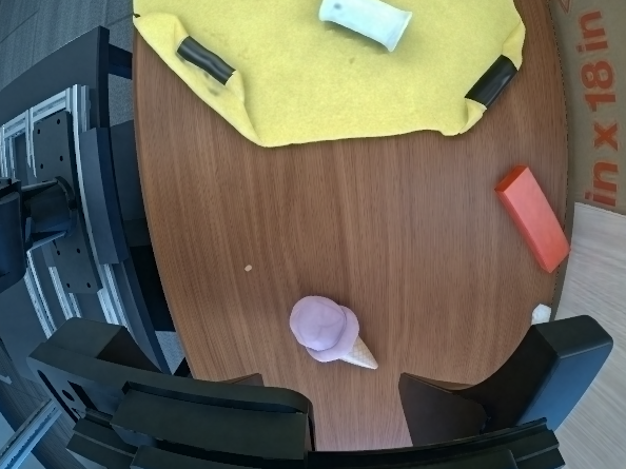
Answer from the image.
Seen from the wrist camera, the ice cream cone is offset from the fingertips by 0.4 cm right.
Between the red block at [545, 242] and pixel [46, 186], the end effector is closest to the red block.
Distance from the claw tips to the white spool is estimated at 20.9 cm.
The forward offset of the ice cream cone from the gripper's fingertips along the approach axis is 4.0 cm.
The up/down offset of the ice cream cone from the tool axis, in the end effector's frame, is 0.7 cm up.
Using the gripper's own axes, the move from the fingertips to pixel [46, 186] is 27.6 cm left, 9.6 cm up and 9.3 cm forward.
